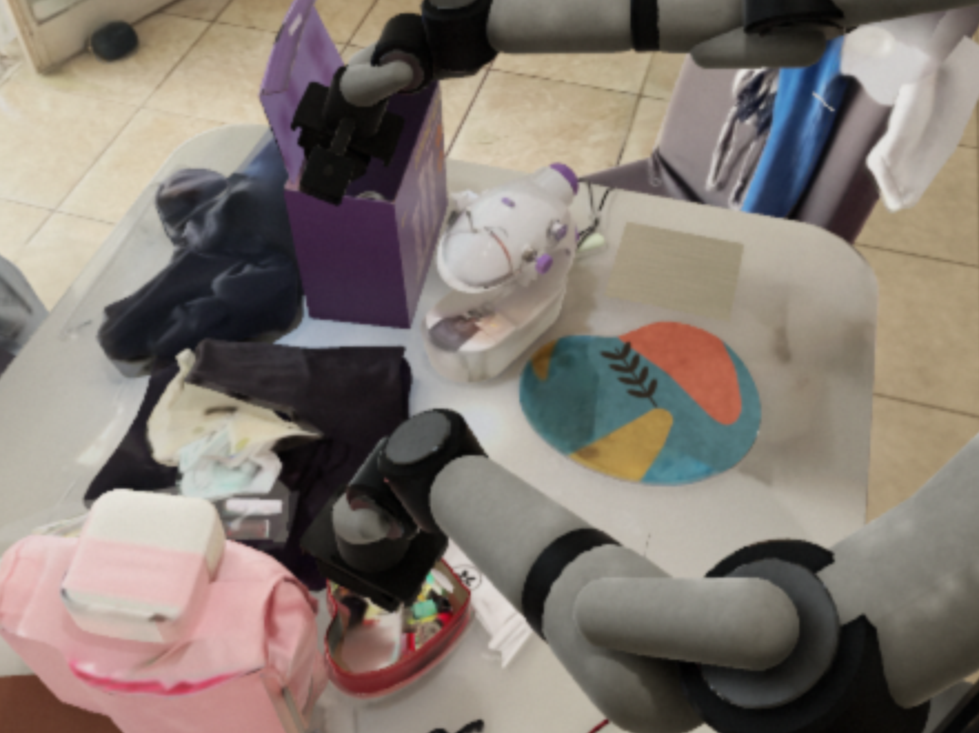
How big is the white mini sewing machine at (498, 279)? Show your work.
Actual size ≈ 22.1 cm
Edges: (473, 381), (525, 175)
Size in pixels = sqrt((525 - 473)^2 + (381 - 175)^2) = 212 px
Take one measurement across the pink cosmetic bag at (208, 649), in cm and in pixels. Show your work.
Actual size ≈ 23.2 cm
Edges: (9, 644), (319, 652)
Size in pixels = sqrt((319 - 9)^2 + (652 - 644)^2) = 310 px
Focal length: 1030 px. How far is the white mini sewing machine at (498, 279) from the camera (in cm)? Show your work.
Depth = focal length * actual size / size in pixels = 1030 * 22.1 / 212 = 107.4 cm
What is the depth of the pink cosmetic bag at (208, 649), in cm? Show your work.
Depth = focal length * actual size / size in pixels = 1030 * 23.2 / 310 = 77.1 cm
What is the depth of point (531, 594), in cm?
52.2
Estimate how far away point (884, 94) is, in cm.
133.0
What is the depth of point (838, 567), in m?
0.418
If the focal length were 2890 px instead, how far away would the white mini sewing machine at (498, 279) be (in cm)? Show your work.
Depth = focal length * actual size / size in pixels = 2890 * 22.1 / 212 = 301.3 cm
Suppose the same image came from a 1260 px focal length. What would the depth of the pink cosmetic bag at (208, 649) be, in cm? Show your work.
Depth = focal length * actual size / size in pixels = 1260 * 23.2 / 310 = 94.3 cm
